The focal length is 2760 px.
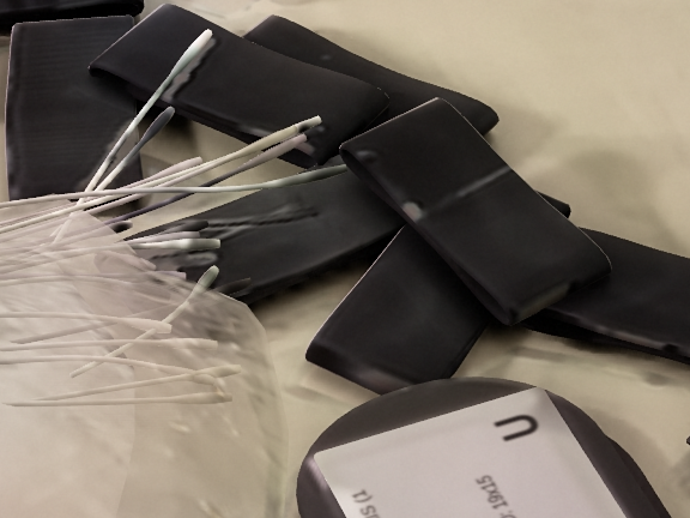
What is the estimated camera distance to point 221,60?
542mm

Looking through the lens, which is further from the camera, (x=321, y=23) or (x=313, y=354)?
(x=321, y=23)

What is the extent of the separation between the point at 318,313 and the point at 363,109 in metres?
0.049

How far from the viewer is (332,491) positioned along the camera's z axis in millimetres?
458

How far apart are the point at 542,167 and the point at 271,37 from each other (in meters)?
0.063

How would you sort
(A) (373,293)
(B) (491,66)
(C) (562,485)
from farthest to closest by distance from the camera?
(B) (491,66) → (A) (373,293) → (C) (562,485)

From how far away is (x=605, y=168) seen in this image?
52.8cm

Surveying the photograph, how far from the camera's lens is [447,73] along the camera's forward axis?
0.552 metres

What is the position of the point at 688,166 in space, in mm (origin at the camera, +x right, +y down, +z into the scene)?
(66, -18, 528)

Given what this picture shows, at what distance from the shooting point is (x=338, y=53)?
0.549m

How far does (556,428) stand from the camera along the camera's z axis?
46.8 centimetres

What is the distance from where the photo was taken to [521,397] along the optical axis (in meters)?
0.474

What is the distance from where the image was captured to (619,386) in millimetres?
483

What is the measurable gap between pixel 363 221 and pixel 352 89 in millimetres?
36

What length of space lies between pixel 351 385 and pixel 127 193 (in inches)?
2.23

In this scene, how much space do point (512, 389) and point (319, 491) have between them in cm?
4.1

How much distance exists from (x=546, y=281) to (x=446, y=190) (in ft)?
0.093

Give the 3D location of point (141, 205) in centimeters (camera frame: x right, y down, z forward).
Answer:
(-3.9, -1.0, 52.3)

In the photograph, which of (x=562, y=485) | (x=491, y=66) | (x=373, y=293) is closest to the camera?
(x=562, y=485)

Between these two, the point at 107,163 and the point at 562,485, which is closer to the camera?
the point at 562,485

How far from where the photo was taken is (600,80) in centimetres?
54.9

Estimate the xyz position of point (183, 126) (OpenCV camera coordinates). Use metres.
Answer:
(-0.032, -0.026, 0.541)

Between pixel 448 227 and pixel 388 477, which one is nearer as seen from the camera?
pixel 388 477
